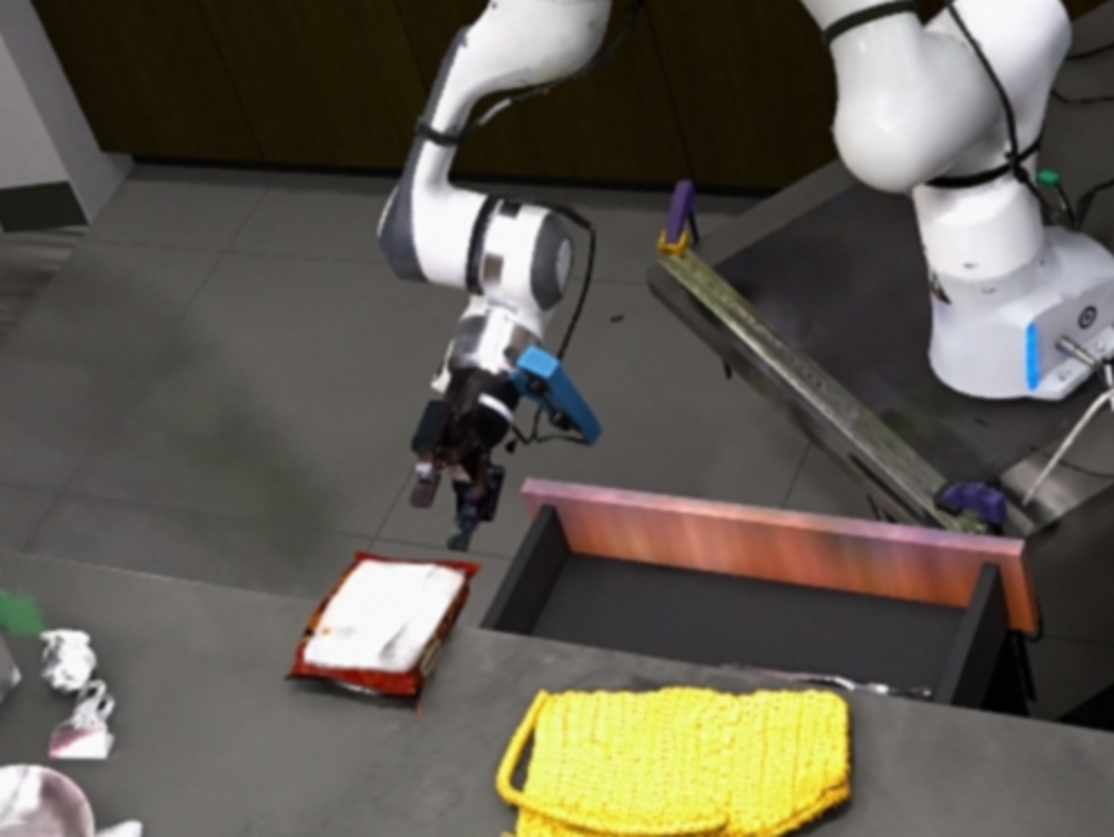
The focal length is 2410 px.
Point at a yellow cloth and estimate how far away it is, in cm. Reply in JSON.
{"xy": [593, 748], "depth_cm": 208.3}
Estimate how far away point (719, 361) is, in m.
3.774
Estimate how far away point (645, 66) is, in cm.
384.3
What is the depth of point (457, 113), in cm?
231.7
